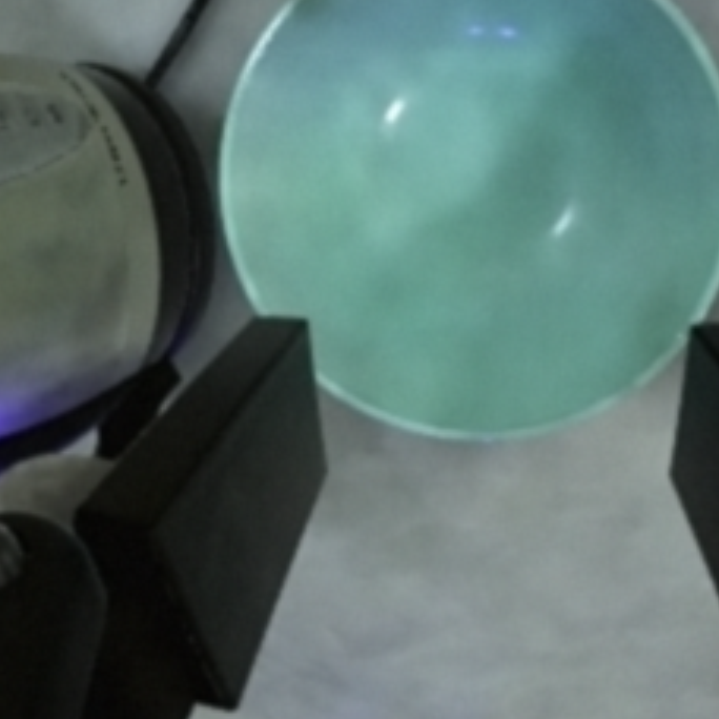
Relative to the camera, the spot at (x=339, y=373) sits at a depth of 18.5 cm.
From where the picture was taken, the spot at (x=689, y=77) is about 12.8 cm away.
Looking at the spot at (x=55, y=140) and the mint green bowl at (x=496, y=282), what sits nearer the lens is the spot at (x=55, y=140).
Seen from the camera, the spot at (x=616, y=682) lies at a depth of 29.4 cm.
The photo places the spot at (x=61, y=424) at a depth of 19.5 cm.
